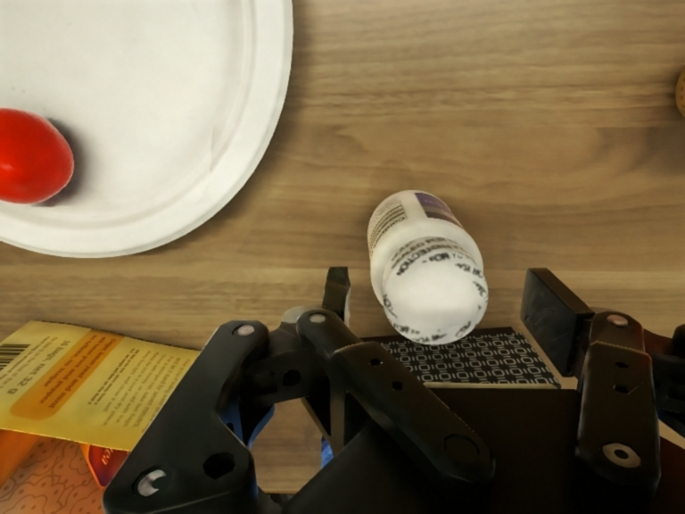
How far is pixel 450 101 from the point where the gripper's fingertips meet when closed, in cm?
9.8

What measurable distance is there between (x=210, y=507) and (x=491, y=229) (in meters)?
0.204

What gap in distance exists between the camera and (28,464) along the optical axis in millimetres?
252

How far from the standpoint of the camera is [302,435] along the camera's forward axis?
29.1 centimetres

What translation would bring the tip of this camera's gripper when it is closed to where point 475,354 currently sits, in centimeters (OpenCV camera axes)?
(3.5, 4.1, 6.0)

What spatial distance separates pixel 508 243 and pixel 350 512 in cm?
20.0

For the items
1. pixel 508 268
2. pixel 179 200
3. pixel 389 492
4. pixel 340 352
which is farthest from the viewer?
pixel 508 268

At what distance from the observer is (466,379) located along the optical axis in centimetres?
21.3

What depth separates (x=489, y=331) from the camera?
0.255 metres

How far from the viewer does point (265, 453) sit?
29.8cm

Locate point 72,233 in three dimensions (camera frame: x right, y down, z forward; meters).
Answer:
(-0.135, -0.012, 0.223)

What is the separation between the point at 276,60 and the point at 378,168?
71 millimetres

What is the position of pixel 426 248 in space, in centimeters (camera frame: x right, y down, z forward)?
(3.0, -0.3, 15.7)

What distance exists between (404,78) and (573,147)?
92mm

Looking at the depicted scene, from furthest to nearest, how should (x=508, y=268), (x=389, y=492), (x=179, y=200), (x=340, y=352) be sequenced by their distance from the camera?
(x=508, y=268) → (x=179, y=200) → (x=340, y=352) → (x=389, y=492)

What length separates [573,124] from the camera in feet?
0.717

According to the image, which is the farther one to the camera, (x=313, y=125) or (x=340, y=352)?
(x=313, y=125)

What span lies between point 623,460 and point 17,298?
303 millimetres

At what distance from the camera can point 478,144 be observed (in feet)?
0.732

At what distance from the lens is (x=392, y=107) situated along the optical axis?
21.8cm

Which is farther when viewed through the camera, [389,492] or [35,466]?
[35,466]

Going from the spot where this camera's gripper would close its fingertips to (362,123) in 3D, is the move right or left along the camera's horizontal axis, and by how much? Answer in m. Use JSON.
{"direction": "left", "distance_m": 0.025}

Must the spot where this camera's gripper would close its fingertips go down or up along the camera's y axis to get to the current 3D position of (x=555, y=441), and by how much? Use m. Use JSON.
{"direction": "down", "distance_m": 0.024}

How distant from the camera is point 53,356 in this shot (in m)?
0.237

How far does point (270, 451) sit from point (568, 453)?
0.253 metres

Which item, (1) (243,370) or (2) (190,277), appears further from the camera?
(2) (190,277)

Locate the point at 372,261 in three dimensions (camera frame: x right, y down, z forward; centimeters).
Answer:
(1.2, 0.2, 18.4)
